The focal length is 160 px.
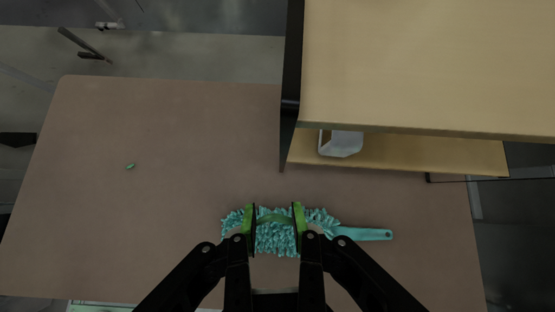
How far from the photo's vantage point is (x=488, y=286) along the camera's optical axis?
3.400 feet

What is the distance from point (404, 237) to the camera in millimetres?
412

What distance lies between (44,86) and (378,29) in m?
1.787

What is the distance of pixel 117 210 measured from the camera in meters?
0.426

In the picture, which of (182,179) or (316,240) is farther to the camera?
(182,179)

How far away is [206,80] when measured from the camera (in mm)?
1467

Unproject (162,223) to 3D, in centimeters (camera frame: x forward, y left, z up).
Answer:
(42.0, 29.7, -17.6)

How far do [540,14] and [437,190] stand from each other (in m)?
0.431

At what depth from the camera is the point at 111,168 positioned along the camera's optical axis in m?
0.448

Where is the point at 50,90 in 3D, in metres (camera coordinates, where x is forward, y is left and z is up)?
(1.035, 1.450, 0.420)

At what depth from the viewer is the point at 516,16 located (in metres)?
0.125

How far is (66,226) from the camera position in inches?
16.49

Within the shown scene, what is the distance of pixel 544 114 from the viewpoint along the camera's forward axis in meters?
0.110

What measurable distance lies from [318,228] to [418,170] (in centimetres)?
27.1

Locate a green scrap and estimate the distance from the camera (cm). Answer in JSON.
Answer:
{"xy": [260, 220], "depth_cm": 15.2}

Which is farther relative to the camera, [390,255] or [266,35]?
[266,35]

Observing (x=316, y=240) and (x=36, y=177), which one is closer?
(x=316, y=240)

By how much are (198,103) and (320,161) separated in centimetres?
40.7
